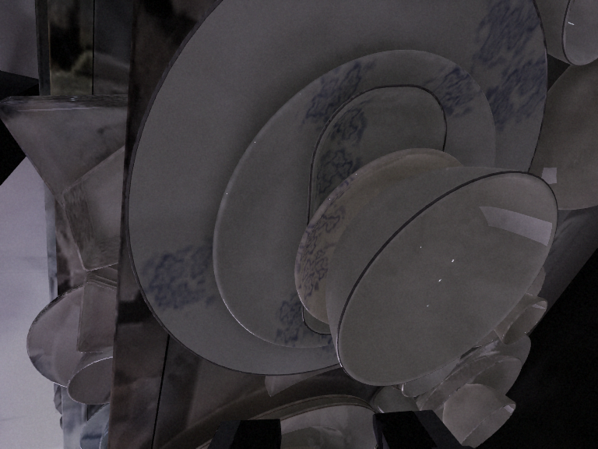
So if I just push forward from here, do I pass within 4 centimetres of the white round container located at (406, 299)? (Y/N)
N.

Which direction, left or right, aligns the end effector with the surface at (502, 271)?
To grasp the surface at (502, 271), the jaws have to slide right.

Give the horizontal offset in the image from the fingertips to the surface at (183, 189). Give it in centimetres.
The left/right displacement of the surface at (183, 189) relative to the tool tip is 5.9 centimetres left.

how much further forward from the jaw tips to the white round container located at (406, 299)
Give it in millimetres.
The along-axis distance from the fingertips to the white round container located at (406, 299) works out to 115 millimetres.

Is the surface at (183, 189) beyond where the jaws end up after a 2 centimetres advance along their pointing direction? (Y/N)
Y.

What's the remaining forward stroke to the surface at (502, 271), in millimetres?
The remaining forward travel before the fingers are even with the surface at (502, 271) is 94 millimetres.

